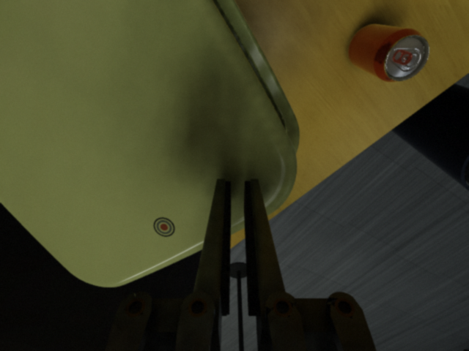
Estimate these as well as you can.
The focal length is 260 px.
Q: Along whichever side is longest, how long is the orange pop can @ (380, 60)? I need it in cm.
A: 11.3
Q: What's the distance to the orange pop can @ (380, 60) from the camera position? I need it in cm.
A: 33.3
